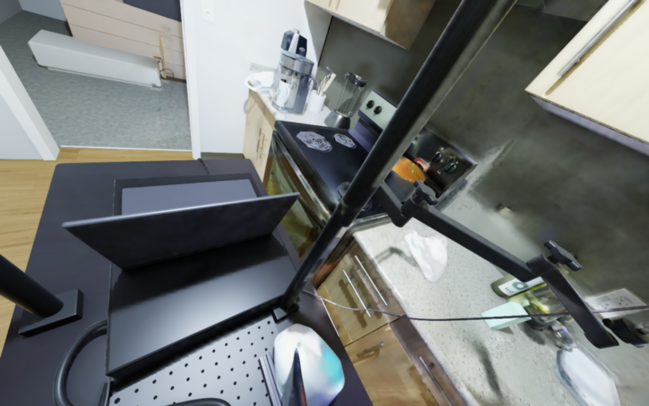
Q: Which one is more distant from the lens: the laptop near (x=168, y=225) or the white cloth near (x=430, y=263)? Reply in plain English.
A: Comparing the laptop near (x=168, y=225) with the white cloth near (x=430, y=263), the object at greater depth is the white cloth.
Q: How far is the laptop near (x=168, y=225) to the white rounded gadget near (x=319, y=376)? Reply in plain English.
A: A straight line from the laptop near (x=168, y=225) to the white rounded gadget near (x=319, y=376) would be 399 millimetres long.
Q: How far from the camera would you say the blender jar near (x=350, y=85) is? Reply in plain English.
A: From where the picture was taken, the blender jar near (x=350, y=85) is about 1265 millimetres away.
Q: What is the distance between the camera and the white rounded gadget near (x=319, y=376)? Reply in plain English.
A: Along the camera's viewing axis, the white rounded gadget near (x=319, y=376) is 391 millimetres out.
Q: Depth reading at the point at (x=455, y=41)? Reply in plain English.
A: Relative to the camera, the point at (x=455, y=41) sits at a depth of 151 millimetres.
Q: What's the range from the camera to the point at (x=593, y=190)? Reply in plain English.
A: The point at (x=593, y=190) is at a depth of 691 millimetres.
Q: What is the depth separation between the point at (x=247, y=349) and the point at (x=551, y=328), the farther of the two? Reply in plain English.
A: Along the optical axis, the point at (x=551, y=328) is offset behind the point at (x=247, y=349) by 269 millimetres.
